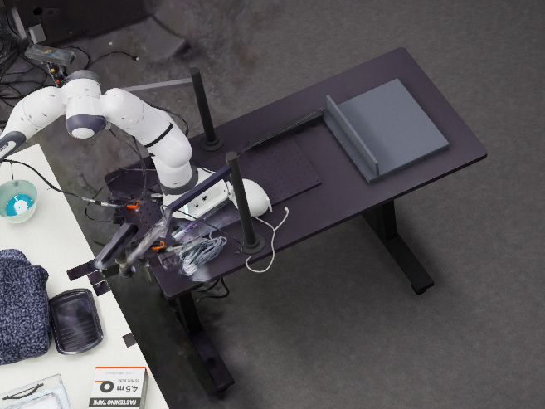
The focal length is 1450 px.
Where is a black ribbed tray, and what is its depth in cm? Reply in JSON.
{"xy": [66, 324], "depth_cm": 468.7}
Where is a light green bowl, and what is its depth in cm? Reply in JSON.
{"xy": [8, 189], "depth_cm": 503.0}
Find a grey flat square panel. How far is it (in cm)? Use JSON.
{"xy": [377, 122], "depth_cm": 507.0}
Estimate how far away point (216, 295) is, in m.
5.634
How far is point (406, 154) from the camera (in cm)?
495.4
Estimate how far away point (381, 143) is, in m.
5.003
